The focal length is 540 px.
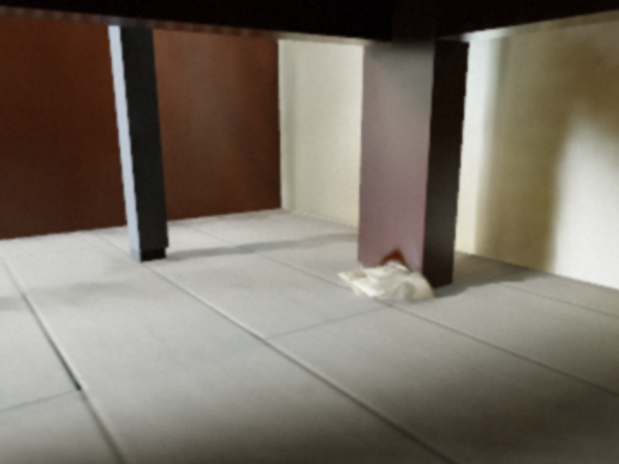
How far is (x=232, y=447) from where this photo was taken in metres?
0.32

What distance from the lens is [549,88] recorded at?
65.6 cm

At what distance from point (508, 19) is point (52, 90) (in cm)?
72.1

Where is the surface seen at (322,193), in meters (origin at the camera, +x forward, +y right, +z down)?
(1.049, 0.025, -0.074)

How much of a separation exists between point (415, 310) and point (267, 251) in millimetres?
303

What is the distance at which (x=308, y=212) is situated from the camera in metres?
1.09

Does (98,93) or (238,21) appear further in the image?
(98,93)

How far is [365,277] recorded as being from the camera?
0.62 metres

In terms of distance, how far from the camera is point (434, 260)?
60.8cm

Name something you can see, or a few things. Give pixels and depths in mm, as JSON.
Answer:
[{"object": "crumpled white paper", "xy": [391, 277], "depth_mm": 600}]

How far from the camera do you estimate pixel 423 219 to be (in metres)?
0.59

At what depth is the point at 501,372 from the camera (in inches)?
16.25

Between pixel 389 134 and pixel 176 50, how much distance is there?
551mm

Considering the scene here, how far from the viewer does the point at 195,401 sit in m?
0.37

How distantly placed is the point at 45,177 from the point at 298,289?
0.54 metres

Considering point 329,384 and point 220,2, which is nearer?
point 329,384

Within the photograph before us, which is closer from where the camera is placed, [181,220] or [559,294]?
[559,294]

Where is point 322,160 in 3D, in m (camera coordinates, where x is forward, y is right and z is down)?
(1.036, 0.024, -0.135)
